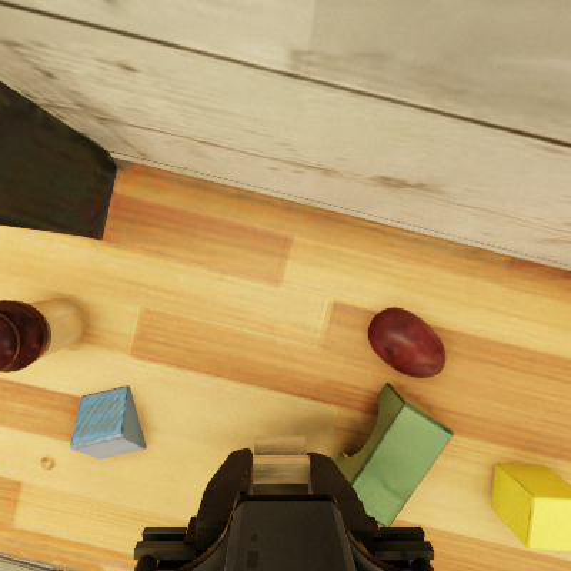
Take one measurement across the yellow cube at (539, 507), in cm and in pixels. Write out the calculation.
Real size ≈ 4.4 cm
Edge pixels: (535, 549), (545, 465)
Apparent size = √((545 - 535)² + (549 - 465)²) = 85 px
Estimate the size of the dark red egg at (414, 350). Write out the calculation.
Real size ≈ 4.6 cm
Edge pixels: (377, 314), (438, 374)
Apparent size = √((438 - 377)² + (374 - 314)²) = 86 px
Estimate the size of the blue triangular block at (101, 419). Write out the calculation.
Real size ≈ 3.7 cm
Edge pixels: (95, 392), (110, 456)
Apparent size = √((110 - 95)² + (456 - 392)²) = 66 px
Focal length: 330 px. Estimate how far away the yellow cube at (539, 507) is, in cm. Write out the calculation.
Distance = focal length × real size / apparent size = 330 × 4.4 / 85 = 17.1 cm
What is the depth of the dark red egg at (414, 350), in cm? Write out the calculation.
Distance = focal length × real size / apparent size = 330 × 4.6 / 86 = 17.7 cm
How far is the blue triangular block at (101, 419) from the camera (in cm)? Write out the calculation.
Distance = focal length × real size / apparent size = 330 × 3.7 / 66 = 18.5 cm
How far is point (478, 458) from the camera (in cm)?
19.2
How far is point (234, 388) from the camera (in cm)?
19.0
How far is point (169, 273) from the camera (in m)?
0.18
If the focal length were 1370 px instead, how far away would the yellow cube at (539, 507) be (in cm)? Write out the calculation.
Distance = focal length × real size / apparent size = 1370 × 4.4 / 85 = 70.9 cm
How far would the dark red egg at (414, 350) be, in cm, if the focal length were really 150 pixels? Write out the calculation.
Distance = focal length × real size / apparent size = 150 × 4.6 / 86 = 8.0 cm
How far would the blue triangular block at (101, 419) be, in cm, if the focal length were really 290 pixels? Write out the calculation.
Distance = focal length × real size / apparent size = 290 × 3.7 / 66 = 16.3 cm
